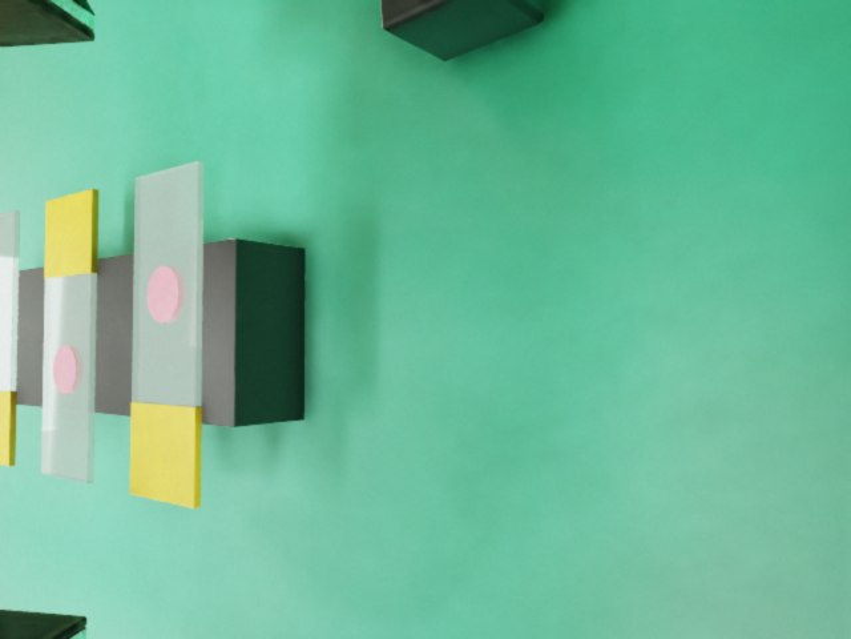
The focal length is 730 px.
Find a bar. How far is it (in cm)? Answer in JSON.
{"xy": [238, 305], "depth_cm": 15.5}
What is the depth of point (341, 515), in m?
0.16
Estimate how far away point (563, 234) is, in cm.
13.0
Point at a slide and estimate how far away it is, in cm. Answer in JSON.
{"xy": [168, 392], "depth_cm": 16.5}
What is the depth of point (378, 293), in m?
0.16
